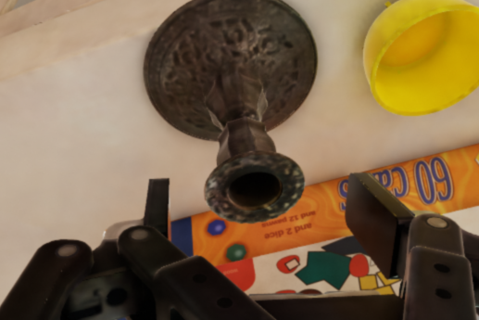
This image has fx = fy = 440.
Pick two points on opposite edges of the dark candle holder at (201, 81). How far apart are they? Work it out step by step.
Real size ≈ 8.4 cm
Opposite edges: (187, 134), (317, 62)
Size in pixels = √((317 − 187)² + (134 − 62)²) = 149 px
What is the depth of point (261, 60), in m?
0.221
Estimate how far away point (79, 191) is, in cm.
30.0
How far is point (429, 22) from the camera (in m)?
0.226
